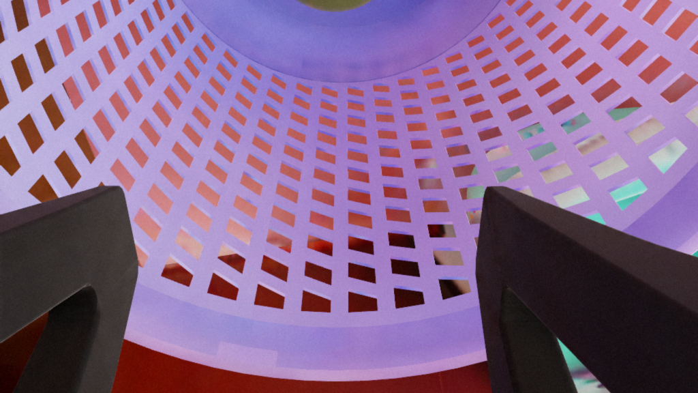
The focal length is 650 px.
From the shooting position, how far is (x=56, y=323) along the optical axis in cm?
7.8

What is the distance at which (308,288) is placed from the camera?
239 mm

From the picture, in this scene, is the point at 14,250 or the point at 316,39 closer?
the point at 14,250

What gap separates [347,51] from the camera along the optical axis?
0.39m

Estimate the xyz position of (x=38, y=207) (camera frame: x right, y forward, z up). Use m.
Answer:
(-0.033, 0.070, -0.001)

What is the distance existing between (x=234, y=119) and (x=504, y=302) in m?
0.25

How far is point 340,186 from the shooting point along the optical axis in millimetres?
289

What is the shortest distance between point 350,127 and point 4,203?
0.563 ft

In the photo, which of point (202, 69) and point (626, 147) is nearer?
point (626, 147)

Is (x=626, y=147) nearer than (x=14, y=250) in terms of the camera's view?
No

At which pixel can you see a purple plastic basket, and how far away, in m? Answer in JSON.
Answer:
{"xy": [410, 347], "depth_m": 0.216}

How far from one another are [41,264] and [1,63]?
17.7 cm

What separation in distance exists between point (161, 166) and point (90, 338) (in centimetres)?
18.9

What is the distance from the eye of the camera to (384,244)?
0.26m

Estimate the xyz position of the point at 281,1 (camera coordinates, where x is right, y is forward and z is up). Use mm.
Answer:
(-42, 409, 122)

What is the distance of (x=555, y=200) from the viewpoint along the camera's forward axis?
0.767 feet

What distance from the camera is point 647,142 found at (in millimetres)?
213

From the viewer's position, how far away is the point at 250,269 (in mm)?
242
